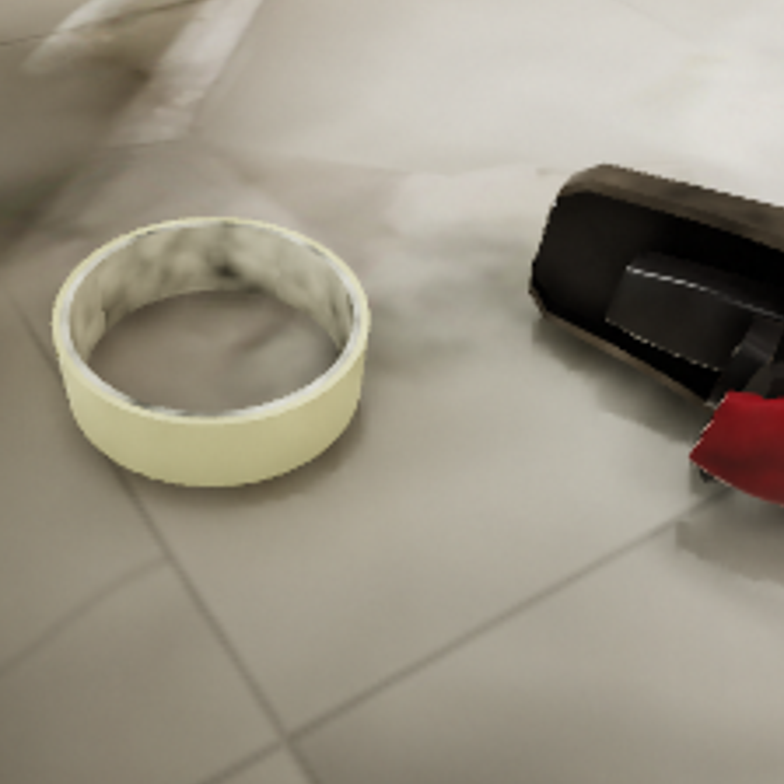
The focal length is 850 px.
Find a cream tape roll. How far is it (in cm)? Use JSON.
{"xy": [120, 274], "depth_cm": 24.4}
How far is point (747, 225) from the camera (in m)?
0.20
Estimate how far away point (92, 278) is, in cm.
23.4
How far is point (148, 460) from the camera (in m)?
0.21
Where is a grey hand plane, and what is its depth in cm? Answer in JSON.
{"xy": [768, 320], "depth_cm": 20.0}
